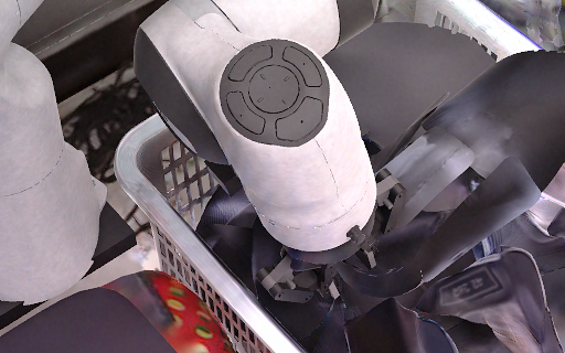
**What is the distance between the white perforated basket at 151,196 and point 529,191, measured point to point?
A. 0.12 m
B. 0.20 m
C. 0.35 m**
C

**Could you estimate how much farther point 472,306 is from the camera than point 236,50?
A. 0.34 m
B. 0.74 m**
A

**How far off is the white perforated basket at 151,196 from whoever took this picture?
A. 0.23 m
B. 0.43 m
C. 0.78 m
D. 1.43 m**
D

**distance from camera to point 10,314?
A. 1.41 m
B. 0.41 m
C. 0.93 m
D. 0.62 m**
A

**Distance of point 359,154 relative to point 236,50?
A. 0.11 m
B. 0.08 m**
A

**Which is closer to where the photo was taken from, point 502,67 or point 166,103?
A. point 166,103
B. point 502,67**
A

